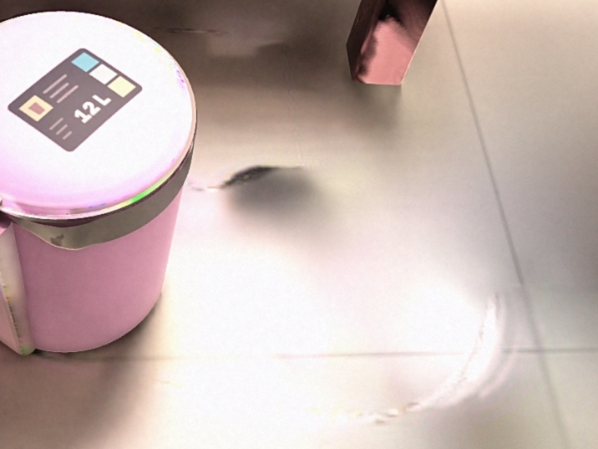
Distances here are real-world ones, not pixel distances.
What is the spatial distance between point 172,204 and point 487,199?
1.842ft

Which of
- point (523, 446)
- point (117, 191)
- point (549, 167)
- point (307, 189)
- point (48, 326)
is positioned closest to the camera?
point (117, 191)

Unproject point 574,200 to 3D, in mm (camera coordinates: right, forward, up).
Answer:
(404, 1322, 36)

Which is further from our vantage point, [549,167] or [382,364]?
[549,167]

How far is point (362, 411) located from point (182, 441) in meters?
0.22

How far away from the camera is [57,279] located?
34.76 inches

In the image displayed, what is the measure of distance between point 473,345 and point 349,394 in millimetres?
183

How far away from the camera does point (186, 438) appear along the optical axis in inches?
40.20

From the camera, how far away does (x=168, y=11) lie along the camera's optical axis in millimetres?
1367

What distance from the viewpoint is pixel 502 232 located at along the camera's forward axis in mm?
1266

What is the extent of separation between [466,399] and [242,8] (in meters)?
0.69

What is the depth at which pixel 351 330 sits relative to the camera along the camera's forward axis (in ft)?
3.73

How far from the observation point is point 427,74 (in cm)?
140.2

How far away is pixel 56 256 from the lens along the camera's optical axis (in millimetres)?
842

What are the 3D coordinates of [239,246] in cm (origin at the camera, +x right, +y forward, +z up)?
(-7.8, 116.9, -2.8)

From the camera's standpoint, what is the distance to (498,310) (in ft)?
3.92
